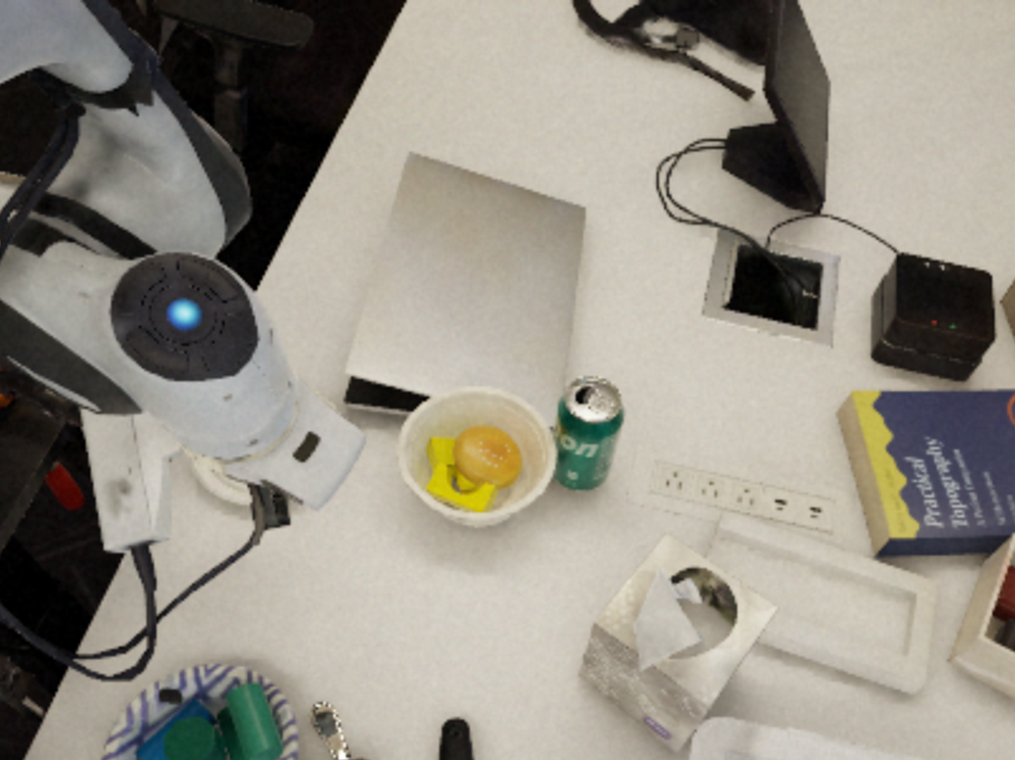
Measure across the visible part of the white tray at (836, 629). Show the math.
Physical size: about 11.7 cm
Opposite edges: (803, 656), (839, 548)
Size in pixels = sqrt((839 - 803)^2 + (656 - 548)^2) = 114 px
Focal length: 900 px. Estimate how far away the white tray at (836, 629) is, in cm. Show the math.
Depth = focal length * physical size / size in pixels = 900 * 11.7 / 114 = 92.4 cm
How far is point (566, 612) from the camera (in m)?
0.861
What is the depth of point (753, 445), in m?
0.985
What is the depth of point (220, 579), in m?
0.842
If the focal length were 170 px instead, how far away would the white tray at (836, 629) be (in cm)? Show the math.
Depth = focal length * physical size / size in pixels = 170 * 11.7 / 114 = 17.4 cm
